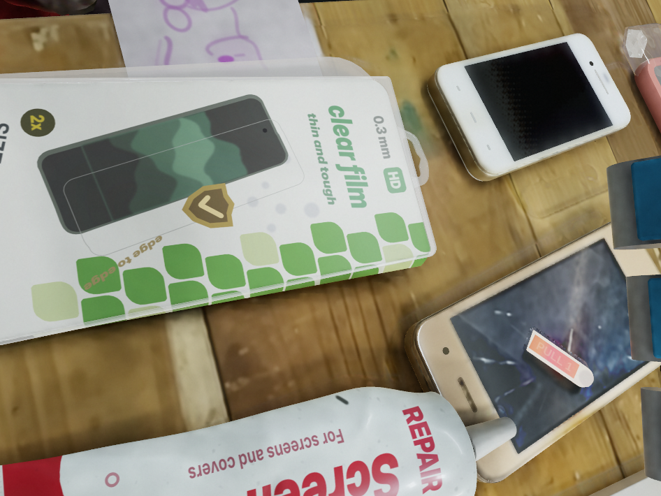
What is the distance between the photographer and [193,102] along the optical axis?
0.656ft

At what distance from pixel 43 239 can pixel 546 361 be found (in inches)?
7.61

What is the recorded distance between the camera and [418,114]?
25.0 centimetres

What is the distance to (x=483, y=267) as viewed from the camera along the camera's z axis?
23.8 centimetres

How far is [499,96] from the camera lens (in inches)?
10.11

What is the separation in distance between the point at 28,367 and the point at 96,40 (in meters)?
0.125

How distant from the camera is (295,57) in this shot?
0.233m

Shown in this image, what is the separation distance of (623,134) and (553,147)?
0.224 feet

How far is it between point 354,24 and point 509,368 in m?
0.172

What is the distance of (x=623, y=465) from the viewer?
234 millimetres

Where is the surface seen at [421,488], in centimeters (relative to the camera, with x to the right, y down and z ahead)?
(2.9, 7.8, 16.9)

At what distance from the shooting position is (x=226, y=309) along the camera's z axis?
0.637 feet

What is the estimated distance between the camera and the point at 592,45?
0.292 meters

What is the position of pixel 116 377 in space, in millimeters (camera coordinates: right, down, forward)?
(-71, 43, 176)

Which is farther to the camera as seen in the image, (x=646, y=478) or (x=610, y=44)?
(x=610, y=44)

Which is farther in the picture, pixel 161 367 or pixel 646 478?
pixel 646 478

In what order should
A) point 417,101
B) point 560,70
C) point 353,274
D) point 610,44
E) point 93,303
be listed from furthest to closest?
point 610,44, point 560,70, point 417,101, point 353,274, point 93,303
